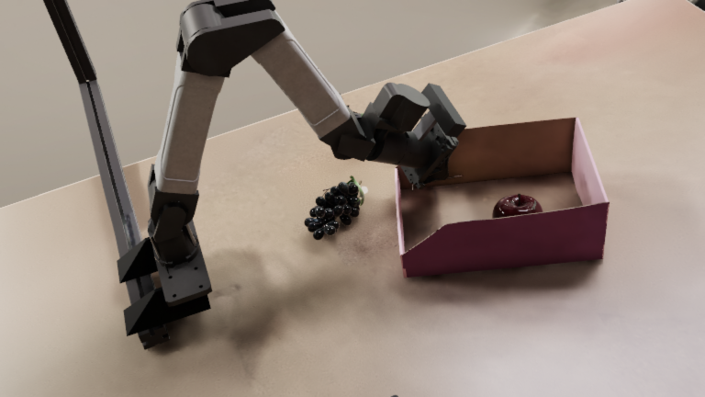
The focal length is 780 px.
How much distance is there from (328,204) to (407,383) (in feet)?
1.186

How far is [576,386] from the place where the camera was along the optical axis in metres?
1.035

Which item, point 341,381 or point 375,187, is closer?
point 341,381

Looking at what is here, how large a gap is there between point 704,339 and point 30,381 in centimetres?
97.3

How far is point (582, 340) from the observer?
1.087m

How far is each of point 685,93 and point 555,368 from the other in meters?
0.679

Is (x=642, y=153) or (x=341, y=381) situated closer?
(x=341, y=381)

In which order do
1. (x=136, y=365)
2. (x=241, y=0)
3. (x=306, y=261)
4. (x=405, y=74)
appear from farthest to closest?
(x=405, y=74) → (x=306, y=261) → (x=136, y=365) → (x=241, y=0)

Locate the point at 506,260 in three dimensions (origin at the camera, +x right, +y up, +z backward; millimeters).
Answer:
(235, -95, -1192)

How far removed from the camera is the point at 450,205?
4.329 feet

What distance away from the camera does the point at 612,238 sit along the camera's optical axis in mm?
1218

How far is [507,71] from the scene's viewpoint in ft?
5.225

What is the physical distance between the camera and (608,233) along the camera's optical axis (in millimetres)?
1227

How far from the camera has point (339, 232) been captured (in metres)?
1.314

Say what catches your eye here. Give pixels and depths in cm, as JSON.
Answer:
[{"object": "dark grapes", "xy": [326, 221], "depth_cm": 129.1}]

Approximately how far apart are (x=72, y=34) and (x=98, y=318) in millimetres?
696

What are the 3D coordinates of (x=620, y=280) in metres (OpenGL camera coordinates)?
(0.397, -0.122, -1.155)

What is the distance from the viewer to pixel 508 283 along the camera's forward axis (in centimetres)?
118.1
